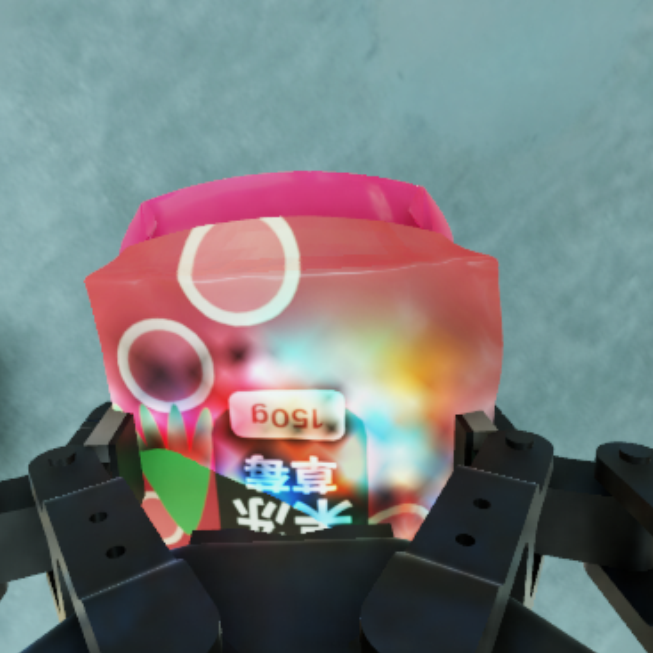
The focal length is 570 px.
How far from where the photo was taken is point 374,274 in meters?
0.110

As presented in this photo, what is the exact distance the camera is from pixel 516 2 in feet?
0.662

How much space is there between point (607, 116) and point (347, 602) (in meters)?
0.207

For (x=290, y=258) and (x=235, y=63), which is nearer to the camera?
(x=290, y=258)

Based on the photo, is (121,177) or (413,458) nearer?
(413,458)

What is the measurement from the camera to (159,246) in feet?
0.383

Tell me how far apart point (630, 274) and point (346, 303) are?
0.169 m

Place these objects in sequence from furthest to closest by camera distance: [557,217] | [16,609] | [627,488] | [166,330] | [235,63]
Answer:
1. [16,609]
2. [557,217]
3. [235,63]
4. [166,330]
5. [627,488]

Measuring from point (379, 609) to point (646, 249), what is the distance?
0.216 m

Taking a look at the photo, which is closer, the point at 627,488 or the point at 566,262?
the point at 627,488

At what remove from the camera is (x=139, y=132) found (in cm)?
20.4

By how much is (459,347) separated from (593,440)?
0.165m

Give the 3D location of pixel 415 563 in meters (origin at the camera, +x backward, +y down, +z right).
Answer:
(-0.068, 0.028, 0.010)

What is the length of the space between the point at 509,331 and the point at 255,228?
0.152 m

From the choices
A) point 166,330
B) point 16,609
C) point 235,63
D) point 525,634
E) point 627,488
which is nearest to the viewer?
point 525,634

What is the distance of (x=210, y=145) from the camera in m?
0.207

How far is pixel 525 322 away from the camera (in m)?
0.236

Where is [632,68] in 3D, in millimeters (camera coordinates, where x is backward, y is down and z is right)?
(-211, -94, 111)

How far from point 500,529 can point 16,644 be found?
27.8cm

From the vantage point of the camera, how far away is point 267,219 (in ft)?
0.382

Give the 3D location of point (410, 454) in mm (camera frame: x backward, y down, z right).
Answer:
(-125, 27, 18)

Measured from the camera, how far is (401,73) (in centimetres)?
20.5

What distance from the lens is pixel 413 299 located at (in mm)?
114
